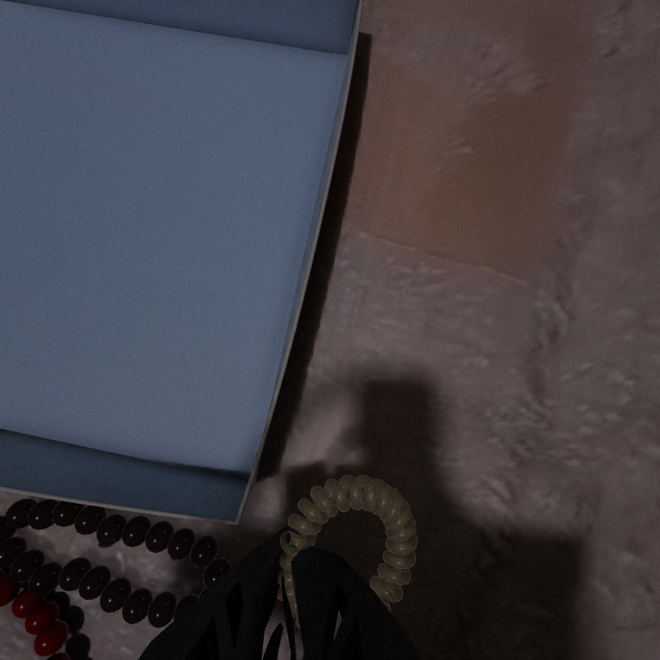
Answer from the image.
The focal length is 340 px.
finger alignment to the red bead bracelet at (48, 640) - left: 9 cm / down: 5 cm
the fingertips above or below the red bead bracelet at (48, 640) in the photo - above
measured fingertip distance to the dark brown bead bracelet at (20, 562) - 11 cm
